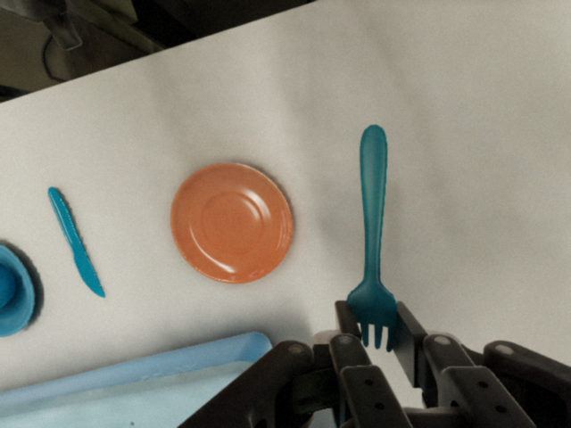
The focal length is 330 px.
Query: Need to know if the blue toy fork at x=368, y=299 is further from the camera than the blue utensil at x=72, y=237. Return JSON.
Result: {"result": false}
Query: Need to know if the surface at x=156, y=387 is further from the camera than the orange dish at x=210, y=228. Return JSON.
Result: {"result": false}
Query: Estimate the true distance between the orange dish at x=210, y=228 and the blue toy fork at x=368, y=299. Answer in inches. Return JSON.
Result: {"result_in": 6.1}
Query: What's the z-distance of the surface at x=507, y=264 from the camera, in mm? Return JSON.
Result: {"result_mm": 243}
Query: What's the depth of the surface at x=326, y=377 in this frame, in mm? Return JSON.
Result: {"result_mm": 111}
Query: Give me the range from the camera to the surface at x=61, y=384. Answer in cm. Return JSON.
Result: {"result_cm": 29.2}
